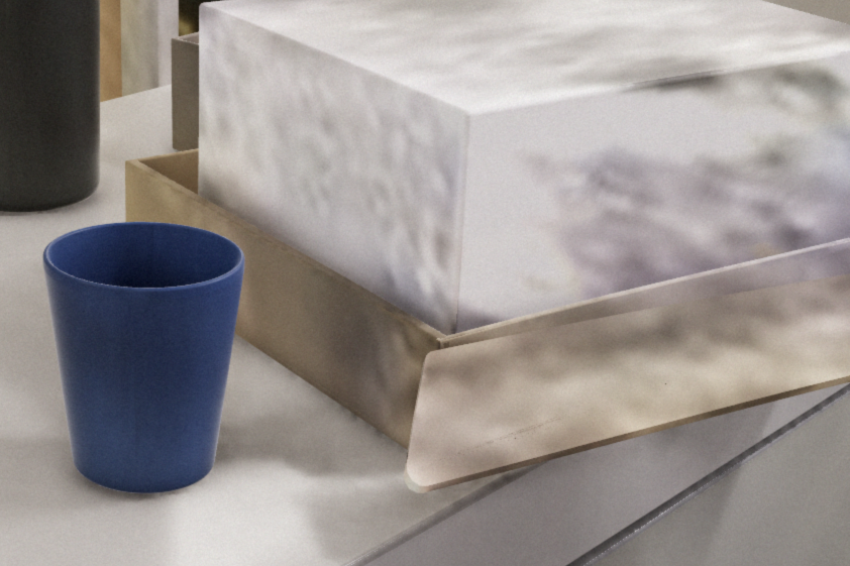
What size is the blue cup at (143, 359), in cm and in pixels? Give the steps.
Actual size ≈ 10.0 cm
Edge pixels: (143, 221), (143, 493)
Size in the image = 493 - 221 = 272 px
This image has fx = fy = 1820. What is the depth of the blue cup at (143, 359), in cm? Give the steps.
Depth = focal length · actual size / size in the image = 1820 · 10.0 / 272 = 66.9 cm
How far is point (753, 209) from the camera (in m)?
0.73
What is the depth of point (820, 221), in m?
0.76
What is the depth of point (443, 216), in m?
0.65
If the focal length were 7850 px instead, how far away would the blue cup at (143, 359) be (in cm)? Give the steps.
Depth = focal length · actual size / size in the image = 7850 · 10.0 / 272 = 288.6 cm
